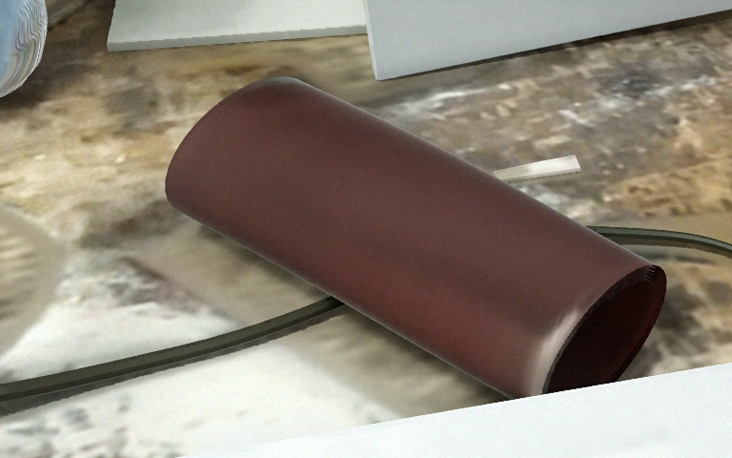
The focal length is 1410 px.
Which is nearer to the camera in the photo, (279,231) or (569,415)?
(569,415)

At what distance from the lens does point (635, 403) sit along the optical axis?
0.230 meters

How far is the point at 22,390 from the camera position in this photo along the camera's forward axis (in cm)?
28.3

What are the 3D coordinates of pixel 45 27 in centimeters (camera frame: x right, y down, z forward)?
(-8.6, -5.4, 37.9)

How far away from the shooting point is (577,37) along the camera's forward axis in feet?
1.263

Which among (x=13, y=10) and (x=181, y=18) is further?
(x=181, y=18)

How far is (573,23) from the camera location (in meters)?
0.382

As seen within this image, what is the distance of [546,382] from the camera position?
0.853 ft

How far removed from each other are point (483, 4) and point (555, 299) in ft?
0.427

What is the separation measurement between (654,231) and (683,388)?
0.289 ft

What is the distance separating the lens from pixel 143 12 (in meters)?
0.407

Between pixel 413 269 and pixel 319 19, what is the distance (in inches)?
5.50

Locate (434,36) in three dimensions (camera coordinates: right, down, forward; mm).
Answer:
(18, -51, 374)

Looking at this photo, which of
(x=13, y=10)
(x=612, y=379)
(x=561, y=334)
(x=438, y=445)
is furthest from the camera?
(x=13, y=10)

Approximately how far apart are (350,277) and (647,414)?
0.257 ft

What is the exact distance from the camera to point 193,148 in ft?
1.028

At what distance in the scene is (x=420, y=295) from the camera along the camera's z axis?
275 mm
